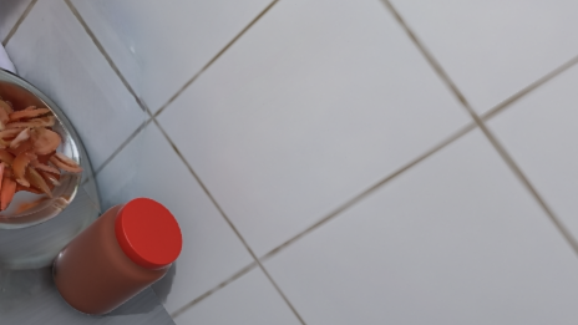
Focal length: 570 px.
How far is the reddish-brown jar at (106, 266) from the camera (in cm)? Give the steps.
Actual size: about 10.9 cm
Opposite edges: (81, 232), (130, 298)
Size in the image = sqrt((130 - 81)^2 + (298 - 232)^2) = 82 px
Depth = focal length * actual size / size in the image = 570 * 10.9 / 82 = 75.8 cm
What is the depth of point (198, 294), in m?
0.855
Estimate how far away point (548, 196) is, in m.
0.606
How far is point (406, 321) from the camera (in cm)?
71.7
